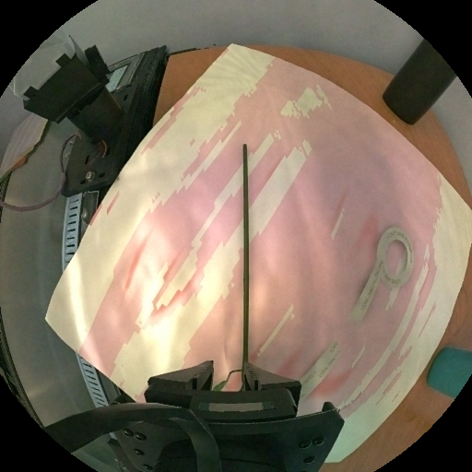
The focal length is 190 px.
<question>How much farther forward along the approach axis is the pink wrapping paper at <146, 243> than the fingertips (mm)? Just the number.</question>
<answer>30</answer>
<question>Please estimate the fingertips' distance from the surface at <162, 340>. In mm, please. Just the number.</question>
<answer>73</answer>
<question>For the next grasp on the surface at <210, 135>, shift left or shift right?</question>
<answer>left</answer>
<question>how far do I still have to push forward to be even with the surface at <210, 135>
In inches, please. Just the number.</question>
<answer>1.5</answer>
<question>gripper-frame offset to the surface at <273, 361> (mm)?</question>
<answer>right by 44; down by 11; forward by 26</answer>
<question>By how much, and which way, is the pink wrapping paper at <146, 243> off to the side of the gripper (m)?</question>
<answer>left by 0.086</answer>
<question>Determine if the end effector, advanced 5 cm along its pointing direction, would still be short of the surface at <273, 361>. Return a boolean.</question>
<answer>false</answer>
